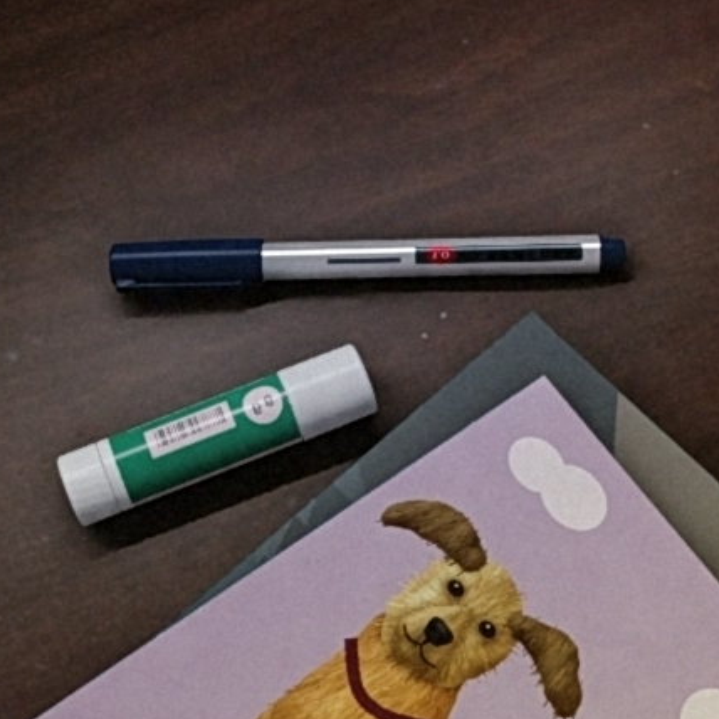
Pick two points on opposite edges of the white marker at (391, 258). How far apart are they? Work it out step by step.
True span ≈ 10.0 cm
Endpoints: (262, 261), (626, 253)
Span in the image = √((626 - 262)² + (261 - 253)²) = 364 px
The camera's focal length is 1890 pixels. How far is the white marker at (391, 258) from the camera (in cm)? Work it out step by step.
Depth = focal length × true span / span in the image = 1890 × 10.0 / 364 = 51.9 cm
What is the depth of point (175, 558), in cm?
49.3
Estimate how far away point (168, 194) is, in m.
0.539
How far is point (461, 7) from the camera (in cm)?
56.4
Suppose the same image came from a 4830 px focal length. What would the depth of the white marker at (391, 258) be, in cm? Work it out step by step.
Depth = focal length × true span / span in the image = 4830 × 10.0 / 364 = 132.7 cm
